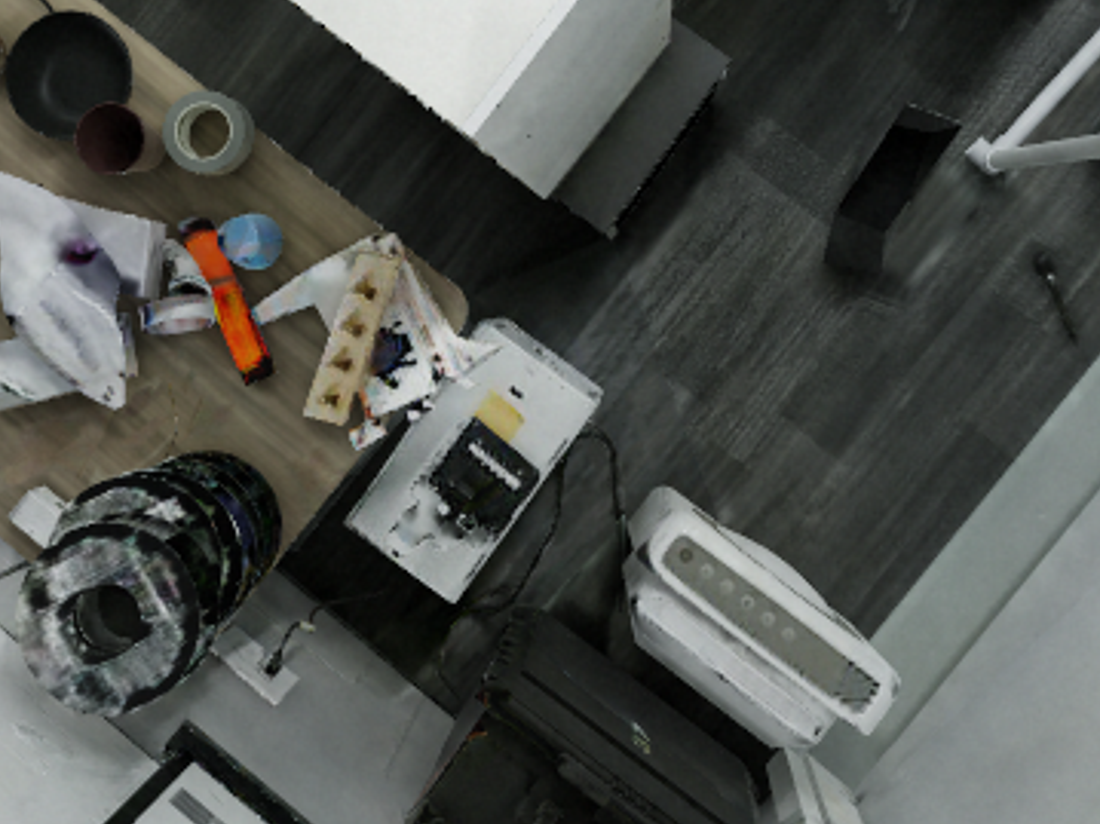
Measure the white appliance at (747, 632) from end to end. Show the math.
Actual size ≈ 42.8 cm
Edges: (631, 541), (872, 729)
Size in pixels = √((872 - 631)² + (729 - 541)²) = 306 px
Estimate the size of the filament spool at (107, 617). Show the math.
Actual size ≈ 21.1 cm
Edges: (25, 659), (211, 566)
Size in pixels = √((211 - 25)² + (659 - 566)²) = 208 px
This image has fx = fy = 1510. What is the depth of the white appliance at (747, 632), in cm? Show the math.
Distance = focal length × actual size / size in pixels = 1510 × 42.8 / 306 = 211.2 cm
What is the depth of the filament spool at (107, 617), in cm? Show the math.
Distance = focal length × actual size / size in pixels = 1510 × 21.1 / 208 = 153.2 cm
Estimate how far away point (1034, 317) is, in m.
2.613
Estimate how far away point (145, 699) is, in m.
1.576
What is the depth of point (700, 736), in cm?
254.2
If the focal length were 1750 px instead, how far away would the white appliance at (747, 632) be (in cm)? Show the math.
Distance = focal length × actual size / size in pixels = 1750 × 42.8 / 306 = 244.8 cm
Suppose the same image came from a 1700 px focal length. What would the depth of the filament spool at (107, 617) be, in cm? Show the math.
Distance = focal length × actual size / size in pixels = 1700 × 21.1 / 208 = 172.5 cm
